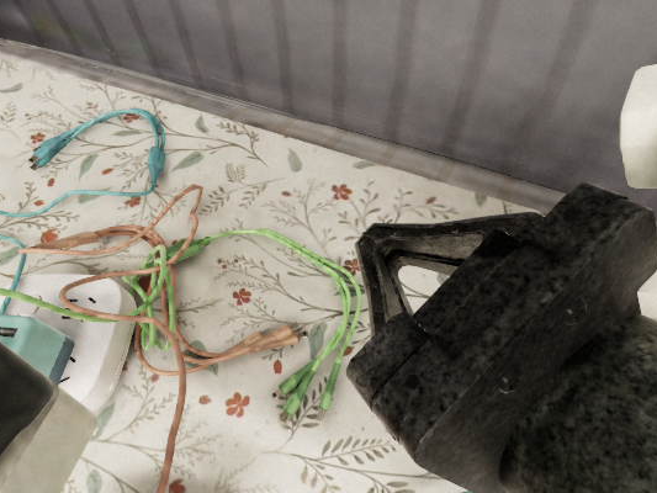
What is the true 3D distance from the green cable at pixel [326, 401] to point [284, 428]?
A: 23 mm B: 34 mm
B
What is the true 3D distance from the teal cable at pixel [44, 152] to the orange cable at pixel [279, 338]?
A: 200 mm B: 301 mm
B
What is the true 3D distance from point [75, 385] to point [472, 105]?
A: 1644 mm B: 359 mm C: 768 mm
B
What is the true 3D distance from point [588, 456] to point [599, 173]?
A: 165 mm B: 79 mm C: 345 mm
C
